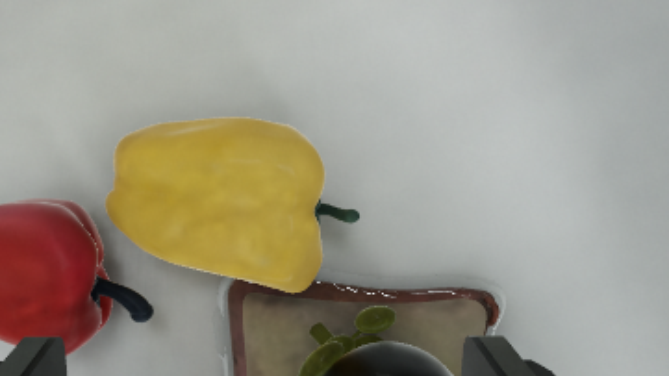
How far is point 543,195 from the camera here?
332mm

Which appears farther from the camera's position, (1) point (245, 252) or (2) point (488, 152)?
(2) point (488, 152)

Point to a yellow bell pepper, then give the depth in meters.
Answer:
(162, 189), 0.276 meters

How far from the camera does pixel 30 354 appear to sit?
0.423 ft

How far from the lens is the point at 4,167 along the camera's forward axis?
1.069 ft

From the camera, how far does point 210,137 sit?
0.893 ft

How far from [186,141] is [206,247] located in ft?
0.131

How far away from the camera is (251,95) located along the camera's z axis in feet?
1.071

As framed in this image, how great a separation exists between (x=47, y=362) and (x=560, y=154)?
0.255 m

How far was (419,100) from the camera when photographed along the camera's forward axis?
328 millimetres

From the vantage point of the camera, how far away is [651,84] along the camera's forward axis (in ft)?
1.084

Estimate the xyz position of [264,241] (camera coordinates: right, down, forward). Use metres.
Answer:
(-0.026, 0.020, 0.272)

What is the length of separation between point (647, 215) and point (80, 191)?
0.251 m

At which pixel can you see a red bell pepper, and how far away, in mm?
(2, 278), 269 mm

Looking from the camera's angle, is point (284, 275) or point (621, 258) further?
point (621, 258)

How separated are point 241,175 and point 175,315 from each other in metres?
0.099

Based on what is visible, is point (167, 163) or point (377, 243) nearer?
point (167, 163)

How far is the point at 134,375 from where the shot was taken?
33.4 centimetres

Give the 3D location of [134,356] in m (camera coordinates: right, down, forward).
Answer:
(-0.093, 0.078, 0.333)
